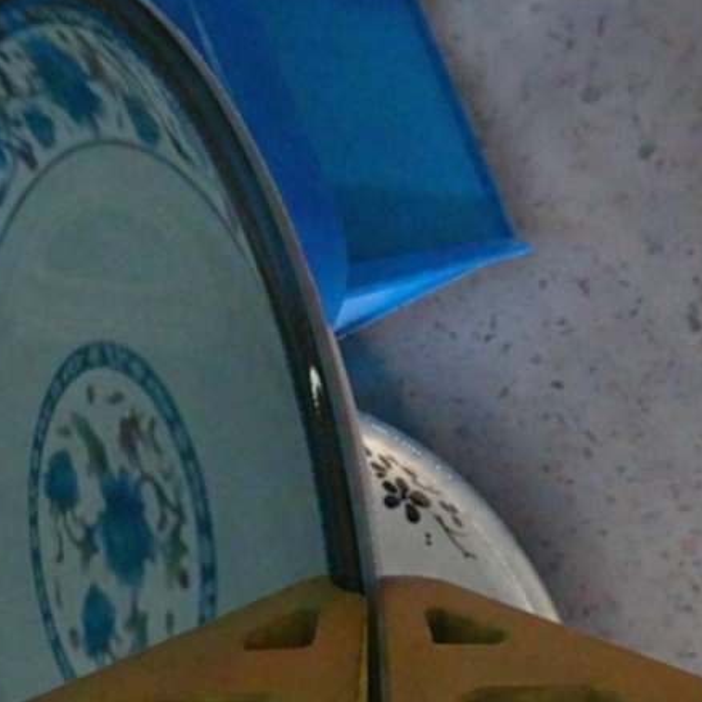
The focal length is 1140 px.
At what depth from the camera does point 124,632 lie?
0.492ft

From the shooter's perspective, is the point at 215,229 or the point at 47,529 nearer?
the point at 215,229

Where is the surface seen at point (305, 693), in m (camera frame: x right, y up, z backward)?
(-0.003, -0.021, -0.071)

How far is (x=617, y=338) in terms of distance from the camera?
0.799 feet

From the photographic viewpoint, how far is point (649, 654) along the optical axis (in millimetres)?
249

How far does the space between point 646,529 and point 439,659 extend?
18.2 cm

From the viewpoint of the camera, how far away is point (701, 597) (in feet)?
0.787

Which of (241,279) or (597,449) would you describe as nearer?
(241,279)

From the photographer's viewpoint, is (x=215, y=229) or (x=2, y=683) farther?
(x=2, y=683)

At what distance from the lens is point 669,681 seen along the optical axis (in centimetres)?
6.9

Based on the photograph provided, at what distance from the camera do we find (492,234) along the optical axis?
24.4cm

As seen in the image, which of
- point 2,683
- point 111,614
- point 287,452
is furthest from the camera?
point 2,683

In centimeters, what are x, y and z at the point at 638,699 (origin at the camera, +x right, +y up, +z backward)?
(1.7, -2.1, -6.7)

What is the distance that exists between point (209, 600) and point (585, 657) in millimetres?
68

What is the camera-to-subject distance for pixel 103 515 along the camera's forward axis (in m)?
0.154

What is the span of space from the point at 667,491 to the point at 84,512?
134mm

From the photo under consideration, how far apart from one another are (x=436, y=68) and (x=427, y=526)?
0.349ft

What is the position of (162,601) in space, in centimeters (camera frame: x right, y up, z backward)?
(-2.3, -3.1, -14.1)

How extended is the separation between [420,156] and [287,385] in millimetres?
125

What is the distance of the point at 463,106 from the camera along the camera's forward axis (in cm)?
25.8

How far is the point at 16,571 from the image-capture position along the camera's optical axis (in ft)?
0.585

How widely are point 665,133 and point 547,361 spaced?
5.6cm

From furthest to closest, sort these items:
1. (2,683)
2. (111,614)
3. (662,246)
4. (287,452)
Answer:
(662,246)
(2,683)
(111,614)
(287,452)
